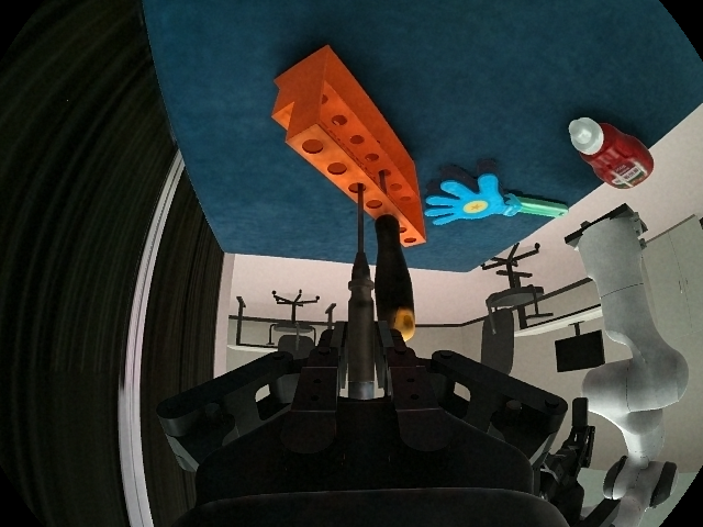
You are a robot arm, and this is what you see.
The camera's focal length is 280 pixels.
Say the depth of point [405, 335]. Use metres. 0.182 metres
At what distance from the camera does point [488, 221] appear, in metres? 0.440 metres
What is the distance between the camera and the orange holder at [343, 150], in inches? 6.2 inches
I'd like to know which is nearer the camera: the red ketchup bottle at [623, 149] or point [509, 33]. point [509, 33]
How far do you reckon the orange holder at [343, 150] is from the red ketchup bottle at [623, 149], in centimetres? 32.1 centimetres
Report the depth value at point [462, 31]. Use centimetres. 15.5 centimetres
